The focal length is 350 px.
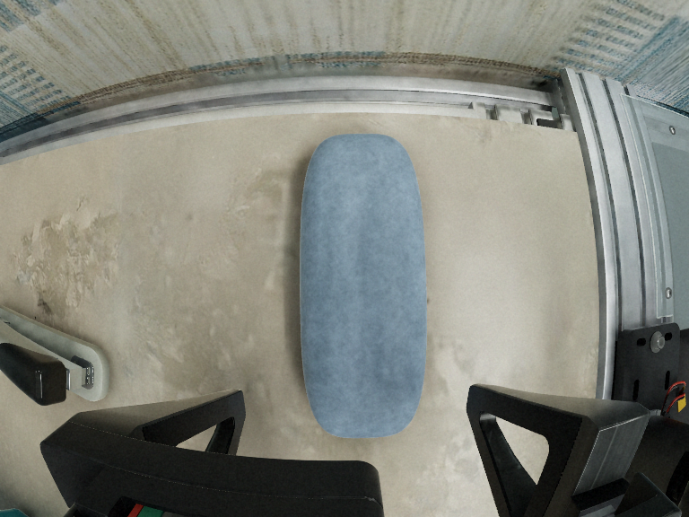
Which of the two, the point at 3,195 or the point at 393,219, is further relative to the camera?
the point at 3,195

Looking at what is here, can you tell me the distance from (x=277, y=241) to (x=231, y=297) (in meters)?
0.043

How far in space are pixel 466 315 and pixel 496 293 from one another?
24 mm

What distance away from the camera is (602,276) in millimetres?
202

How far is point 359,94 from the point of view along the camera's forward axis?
10.22 inches

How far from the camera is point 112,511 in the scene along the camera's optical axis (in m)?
0.033

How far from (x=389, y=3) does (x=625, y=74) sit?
0.221 meters

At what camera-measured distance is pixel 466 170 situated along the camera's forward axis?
0.206 meters

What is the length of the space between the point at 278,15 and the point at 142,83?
14.9 cm

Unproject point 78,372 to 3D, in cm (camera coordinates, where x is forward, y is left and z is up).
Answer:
(17.3, 17.5, -7.5)

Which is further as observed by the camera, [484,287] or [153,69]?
[153,69]

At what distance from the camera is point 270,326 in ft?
0.646

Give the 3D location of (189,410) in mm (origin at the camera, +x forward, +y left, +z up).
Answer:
(82, 42, -42)

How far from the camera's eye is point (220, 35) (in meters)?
0.201

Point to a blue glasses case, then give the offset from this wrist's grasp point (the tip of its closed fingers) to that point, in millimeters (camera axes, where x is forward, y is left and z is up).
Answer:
(378, 220), offset (34, -11, 75)

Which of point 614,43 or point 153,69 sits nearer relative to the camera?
point 614,43

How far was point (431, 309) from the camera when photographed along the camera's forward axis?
196mm

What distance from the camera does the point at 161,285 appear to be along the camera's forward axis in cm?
20.1
